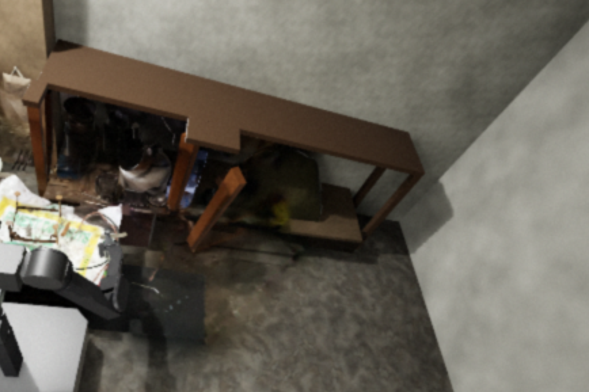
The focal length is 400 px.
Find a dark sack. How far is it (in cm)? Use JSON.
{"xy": [276, 178], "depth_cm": 258.6}
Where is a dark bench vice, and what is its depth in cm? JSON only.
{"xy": [103, 185], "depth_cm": 223.7}
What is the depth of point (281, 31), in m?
2.167
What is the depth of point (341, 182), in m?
3.099
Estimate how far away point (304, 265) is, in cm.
288.9
